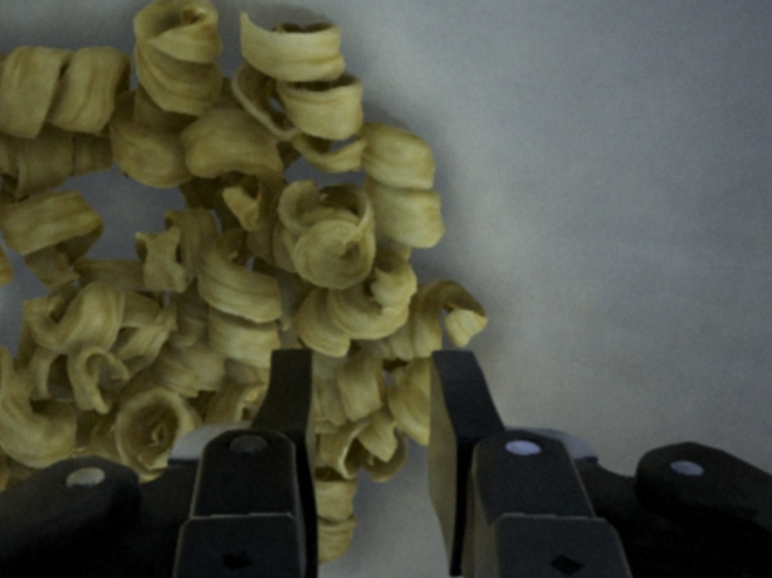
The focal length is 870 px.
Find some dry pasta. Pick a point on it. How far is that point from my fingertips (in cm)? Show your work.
Where the fingertips would meet: at (371, 403), depth ≈ 15.6 cm
Dry pasta: at (241, 303), depth ≈ 18.6 cm
Ahead = object depth - fingertip depth = 18.6 - 15.6 = 3.0 cm
Right of the fingertips ≈ -2.6 cm
Down from the fingertips ≈ -1.9 cm
Total distance = √(ahead² + right² + down²) = √(3.0² + (-2.6)² + (-1.9)²) = 4.4 cm
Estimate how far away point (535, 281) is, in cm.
18.0
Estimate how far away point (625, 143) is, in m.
0.146
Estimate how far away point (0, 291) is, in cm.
19.8
